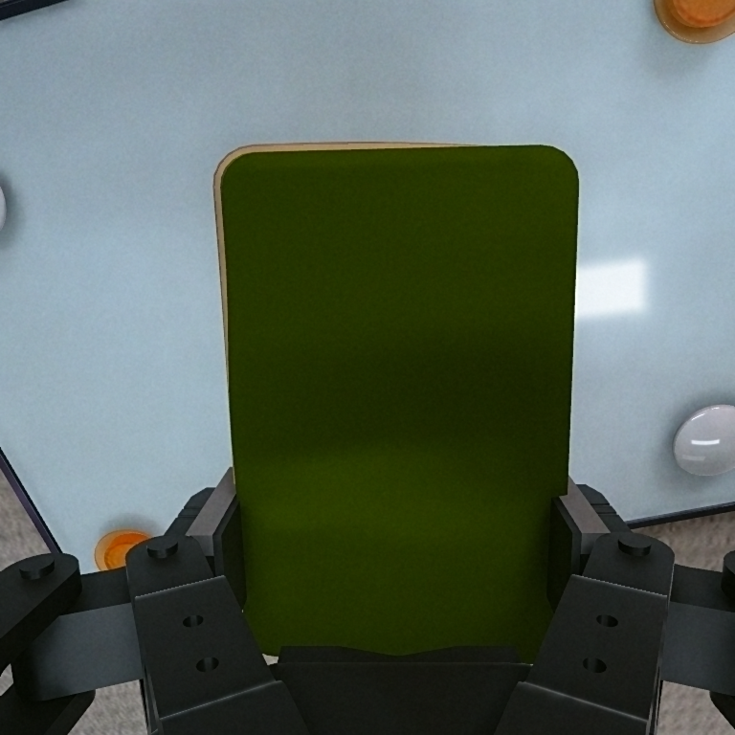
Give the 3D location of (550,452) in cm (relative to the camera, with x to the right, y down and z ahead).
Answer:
(3.6, 1.6, 12.5)

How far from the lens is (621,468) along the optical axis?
0.244 m

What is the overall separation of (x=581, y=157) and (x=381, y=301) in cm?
11.2

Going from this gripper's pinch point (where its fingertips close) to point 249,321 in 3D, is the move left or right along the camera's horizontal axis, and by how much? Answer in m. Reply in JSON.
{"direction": "left", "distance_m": 0.028}

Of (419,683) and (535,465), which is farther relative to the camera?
(535,465)

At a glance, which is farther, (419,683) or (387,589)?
(387,589)

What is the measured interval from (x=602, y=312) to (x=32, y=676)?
0.188 meters

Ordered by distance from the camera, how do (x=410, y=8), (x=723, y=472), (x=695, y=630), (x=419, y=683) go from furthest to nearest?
(x=723, y=472) → (x=410, y=8) → (x=695, y=630) → (x=419, y=683)

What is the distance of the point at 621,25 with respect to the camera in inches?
7.07

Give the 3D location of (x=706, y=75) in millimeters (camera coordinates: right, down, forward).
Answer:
(98, -84, 185)

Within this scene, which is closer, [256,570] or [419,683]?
[419,683]

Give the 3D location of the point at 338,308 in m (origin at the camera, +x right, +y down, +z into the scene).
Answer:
(-0.005, -0.011, 0.119)

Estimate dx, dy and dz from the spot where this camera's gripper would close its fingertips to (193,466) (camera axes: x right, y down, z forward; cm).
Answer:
(-7.3, 0.5, 9.5)

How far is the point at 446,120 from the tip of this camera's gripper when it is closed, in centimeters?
11.5

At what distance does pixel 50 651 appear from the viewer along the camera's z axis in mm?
99

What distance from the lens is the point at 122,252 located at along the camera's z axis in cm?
20.9

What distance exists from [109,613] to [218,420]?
0.138 metres

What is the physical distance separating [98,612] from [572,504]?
8.6 cm

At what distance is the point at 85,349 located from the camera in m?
0.225

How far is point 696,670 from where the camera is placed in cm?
9.9

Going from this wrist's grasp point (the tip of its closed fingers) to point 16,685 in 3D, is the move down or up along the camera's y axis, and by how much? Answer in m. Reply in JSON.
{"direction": "down", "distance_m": 0.018}

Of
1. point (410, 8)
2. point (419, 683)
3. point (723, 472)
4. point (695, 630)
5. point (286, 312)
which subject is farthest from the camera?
point (723, 472)

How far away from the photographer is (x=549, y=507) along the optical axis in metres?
0.128

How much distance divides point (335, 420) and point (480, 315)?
34mm

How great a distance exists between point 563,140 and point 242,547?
0.148 metres

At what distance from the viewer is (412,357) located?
0.396 ft

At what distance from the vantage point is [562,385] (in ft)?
0.401
